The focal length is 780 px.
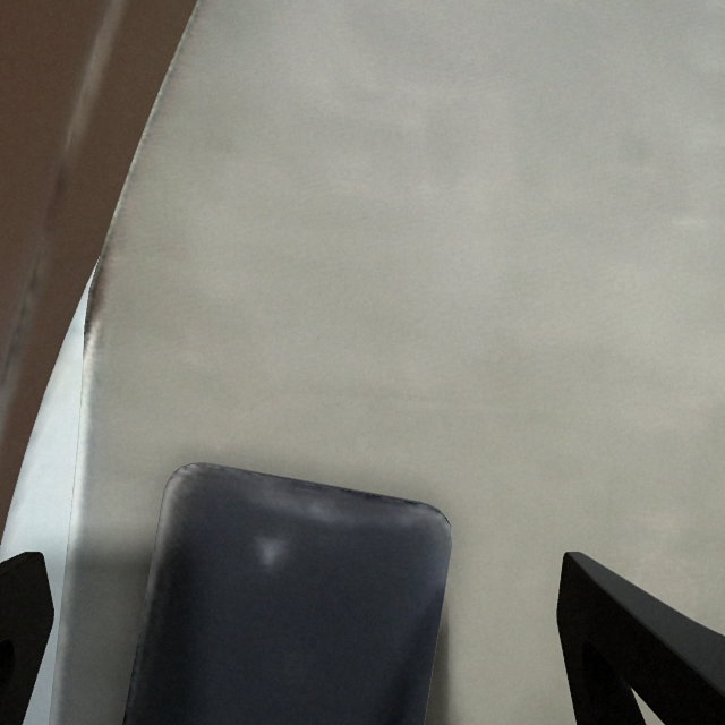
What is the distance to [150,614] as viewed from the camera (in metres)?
0.186

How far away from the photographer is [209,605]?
0.610ft

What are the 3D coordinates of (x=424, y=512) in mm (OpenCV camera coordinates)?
(15, 36, 189)

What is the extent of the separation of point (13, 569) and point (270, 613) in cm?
8.1

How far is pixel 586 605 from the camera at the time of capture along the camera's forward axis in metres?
0.115

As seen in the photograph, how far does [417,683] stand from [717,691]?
0.117 meters

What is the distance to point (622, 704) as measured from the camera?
113 millimetres

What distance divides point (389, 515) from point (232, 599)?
0.139 ft

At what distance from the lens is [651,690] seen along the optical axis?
0.092m

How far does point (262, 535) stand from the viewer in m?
0.188

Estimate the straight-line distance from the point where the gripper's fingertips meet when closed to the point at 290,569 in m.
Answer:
0.058

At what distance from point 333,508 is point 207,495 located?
0.101 feet

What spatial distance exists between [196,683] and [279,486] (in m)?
0.050

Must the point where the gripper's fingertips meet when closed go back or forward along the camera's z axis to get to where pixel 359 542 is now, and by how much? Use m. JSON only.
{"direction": "forward", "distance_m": 0.057}

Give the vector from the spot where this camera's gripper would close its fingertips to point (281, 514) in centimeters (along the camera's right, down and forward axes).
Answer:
(-1.0, 0.0, 5.8)

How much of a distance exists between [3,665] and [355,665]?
8.9 centimetres

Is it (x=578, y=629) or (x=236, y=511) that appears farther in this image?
(x=236, y=511)

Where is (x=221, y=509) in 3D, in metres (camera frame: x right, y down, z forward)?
(-0.034, 0.036, 0.189)

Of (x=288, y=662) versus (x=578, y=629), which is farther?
(x=288, y=662)

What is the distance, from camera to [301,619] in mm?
185

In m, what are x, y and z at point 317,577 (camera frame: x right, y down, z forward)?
(-0.011, 0.052, 0.187)

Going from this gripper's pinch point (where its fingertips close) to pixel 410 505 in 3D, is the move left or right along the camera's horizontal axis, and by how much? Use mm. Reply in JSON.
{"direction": "right", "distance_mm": 21}

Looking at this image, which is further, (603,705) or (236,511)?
(236,511)

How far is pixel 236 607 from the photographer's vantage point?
18.6 centimetres

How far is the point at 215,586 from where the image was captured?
187 millimetres
